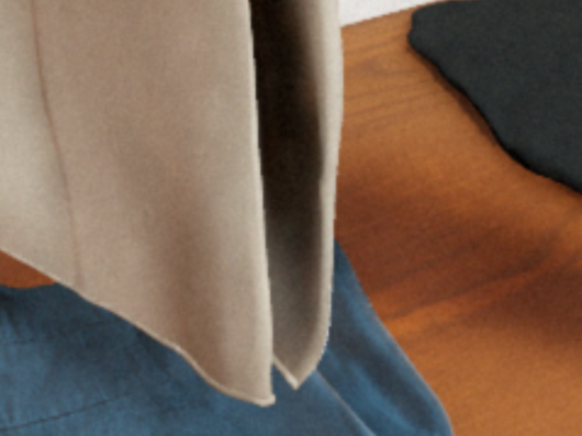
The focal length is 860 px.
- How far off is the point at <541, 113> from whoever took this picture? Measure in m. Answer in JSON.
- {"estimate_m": 0.682}
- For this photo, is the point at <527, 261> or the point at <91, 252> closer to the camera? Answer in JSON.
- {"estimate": "point at <91, 252>"}
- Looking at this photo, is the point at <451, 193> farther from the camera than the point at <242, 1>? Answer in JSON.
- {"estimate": true}
